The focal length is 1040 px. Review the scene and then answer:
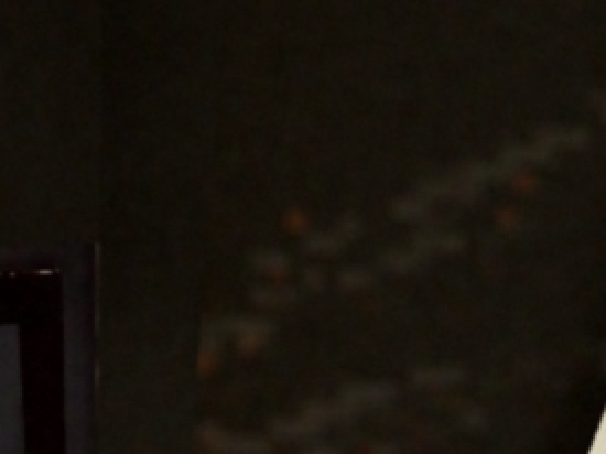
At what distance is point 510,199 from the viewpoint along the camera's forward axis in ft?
7.525

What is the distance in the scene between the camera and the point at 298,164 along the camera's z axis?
2.089 metres

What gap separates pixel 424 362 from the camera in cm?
247.0

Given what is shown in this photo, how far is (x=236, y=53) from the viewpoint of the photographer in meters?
1.931

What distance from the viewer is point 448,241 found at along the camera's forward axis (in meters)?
2.302

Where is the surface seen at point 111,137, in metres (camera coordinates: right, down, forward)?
(-0.223, -0.103, 1.217)

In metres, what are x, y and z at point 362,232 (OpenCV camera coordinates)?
(0.125, 0.013, 2.221)

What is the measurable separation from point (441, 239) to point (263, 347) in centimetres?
45.6

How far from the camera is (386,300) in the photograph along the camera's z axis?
2.338m

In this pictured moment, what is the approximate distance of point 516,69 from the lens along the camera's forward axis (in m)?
2.130

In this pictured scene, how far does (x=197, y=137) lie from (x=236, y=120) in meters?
0.754

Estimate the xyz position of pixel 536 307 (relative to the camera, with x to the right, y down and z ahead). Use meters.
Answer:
(0.550, 0.192, 2.485)

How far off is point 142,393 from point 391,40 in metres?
0.911

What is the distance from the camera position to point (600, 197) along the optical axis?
2.366 metres

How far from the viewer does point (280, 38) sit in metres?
1.943
